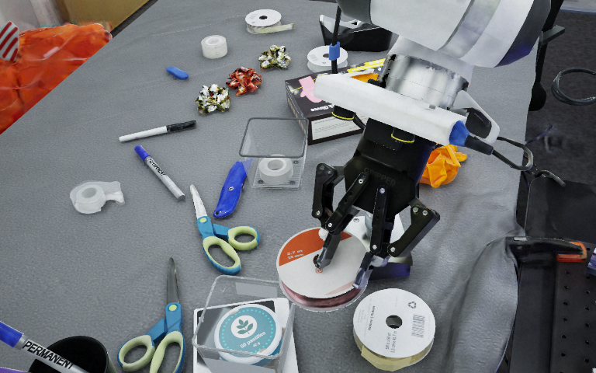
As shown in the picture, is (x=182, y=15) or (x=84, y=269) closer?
(x=84, y=269)

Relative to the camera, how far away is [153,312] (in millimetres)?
777

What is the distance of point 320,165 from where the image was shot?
0.62m

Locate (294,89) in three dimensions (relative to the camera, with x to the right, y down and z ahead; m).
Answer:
(-0.006, -0.173, 1.052)

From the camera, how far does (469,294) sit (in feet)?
2.44

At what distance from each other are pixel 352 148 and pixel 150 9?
74.5 centimetres

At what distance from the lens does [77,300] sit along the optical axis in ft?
2.62

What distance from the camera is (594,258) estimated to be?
74.0cm

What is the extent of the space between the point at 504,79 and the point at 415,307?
59.3 cm

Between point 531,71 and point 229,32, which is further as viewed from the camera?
point 229,32

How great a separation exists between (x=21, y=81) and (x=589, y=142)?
2.03 metres

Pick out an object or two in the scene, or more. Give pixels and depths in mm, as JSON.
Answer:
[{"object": "gold bow", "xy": [209, 98], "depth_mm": 1100}, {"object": "clear box", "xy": [289, 168], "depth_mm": 895}, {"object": "red bow", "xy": [244, 81], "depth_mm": 1156}, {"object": "white marker", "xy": [163, 129], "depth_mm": 1063}, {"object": "white ribbon spool", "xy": [272, 21], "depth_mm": 1325}]

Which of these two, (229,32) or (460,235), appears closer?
(460,235)

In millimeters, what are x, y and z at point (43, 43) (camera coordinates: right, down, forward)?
(-954, -538, 2201)

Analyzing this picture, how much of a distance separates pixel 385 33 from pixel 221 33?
0.38 metres

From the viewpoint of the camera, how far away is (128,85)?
1199mm

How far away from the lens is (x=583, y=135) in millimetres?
2123

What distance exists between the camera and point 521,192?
192.7 centimetres
